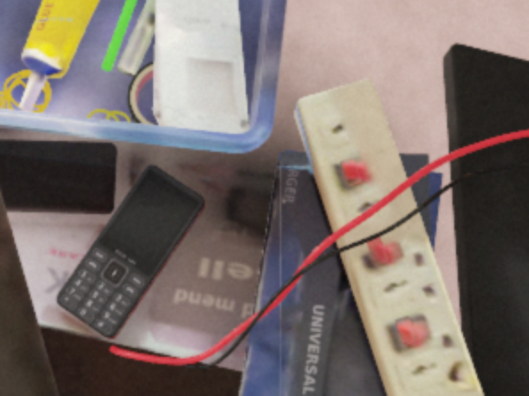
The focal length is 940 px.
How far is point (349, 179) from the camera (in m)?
0.573
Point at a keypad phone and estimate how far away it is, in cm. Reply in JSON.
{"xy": [105, 273], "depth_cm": 61.7}
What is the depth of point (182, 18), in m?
0.636
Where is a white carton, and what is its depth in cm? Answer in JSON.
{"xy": [212, 49], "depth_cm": 63.3}
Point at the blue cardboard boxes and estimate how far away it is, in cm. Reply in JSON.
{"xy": [266, 357], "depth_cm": 59.1}
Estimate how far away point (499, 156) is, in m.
0.604
